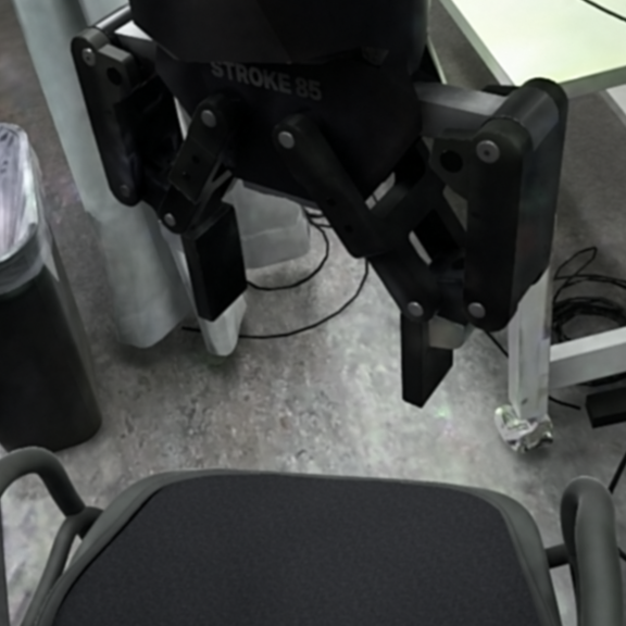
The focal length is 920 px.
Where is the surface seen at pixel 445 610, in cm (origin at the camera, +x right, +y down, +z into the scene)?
(12.8, 29.0, 91.1)

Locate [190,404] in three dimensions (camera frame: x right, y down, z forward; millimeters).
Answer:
(-232, 174, 1725)

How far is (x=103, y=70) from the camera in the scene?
262 millimetres

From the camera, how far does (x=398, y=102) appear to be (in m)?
0.216

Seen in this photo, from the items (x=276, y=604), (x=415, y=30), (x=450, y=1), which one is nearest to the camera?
(x=415, y=30)

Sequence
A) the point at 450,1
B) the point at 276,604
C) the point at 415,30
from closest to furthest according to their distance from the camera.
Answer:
the point at 415,30 → the point at 276,604 → the point at 450,1

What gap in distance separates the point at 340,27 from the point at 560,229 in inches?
70.75

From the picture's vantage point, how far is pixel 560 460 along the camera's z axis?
1.547m

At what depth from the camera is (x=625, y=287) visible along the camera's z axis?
1.782 meters

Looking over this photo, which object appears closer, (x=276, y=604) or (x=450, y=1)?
(x=276, y=604)

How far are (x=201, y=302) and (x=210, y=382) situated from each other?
145.9cm

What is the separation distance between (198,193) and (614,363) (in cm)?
131.6

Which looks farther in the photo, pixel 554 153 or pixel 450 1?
pixel 450 1

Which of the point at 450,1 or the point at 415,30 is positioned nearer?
the point at 415,30

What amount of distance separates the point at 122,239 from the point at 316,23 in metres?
1.358

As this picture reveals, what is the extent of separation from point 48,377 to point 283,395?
436 millimetres

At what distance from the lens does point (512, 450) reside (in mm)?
1571

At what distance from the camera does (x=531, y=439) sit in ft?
4.932

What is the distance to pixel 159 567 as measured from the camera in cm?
98.8

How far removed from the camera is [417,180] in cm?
25.0

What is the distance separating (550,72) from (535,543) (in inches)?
20.01

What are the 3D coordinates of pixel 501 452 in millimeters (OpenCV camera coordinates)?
(315, 235, 1571)

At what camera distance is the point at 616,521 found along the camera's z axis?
1.461 metres
